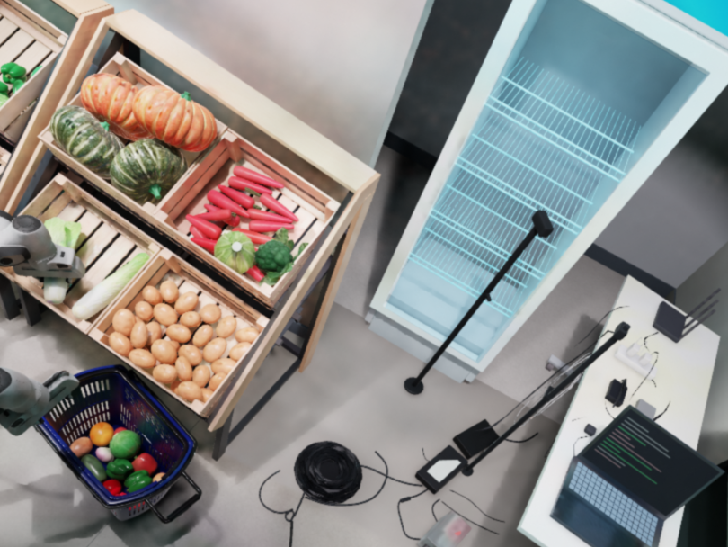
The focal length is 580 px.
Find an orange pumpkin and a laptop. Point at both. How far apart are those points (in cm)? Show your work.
Orange pumpkin: pixel (190, 124), depth: about 165.5 cm
Laptop: pixel (628, 483), depth: about 183.3 cm
Difference in the image plane: about 171.0 cm
Depth difference = 183.3 - 165.5 = 17.8 cm
Total distance = sqrt(difference in the image plane^2 + depth difference^2) = sqrt(171.0^2 + 17.8^2) = 171.9 cm
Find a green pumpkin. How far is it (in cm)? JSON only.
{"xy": [84, 130], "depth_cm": 168.1}
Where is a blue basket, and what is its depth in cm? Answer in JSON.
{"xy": [163, 413], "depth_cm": 190.9}
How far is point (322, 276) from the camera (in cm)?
207.5
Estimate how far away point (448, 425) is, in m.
2.676
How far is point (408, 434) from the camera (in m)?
2.578
